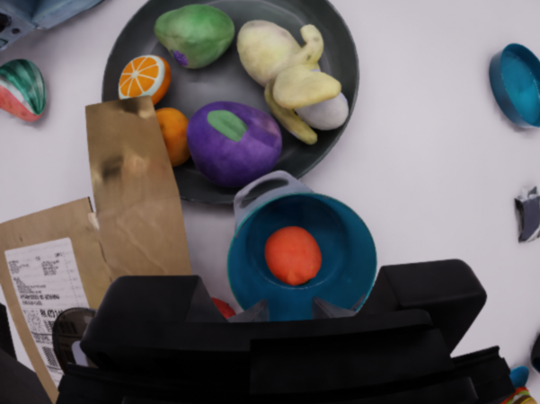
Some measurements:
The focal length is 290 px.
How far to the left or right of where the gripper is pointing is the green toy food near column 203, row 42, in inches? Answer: left: 2.6 in
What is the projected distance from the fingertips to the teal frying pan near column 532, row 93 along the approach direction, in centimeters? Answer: 20.8 cm
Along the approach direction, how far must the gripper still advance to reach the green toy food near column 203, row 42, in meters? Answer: 0.155 m
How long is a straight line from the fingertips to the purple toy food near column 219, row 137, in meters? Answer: 0.128 m
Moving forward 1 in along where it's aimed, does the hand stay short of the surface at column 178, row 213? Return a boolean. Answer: true
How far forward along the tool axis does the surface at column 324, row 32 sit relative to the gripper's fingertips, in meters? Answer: 0.208 m
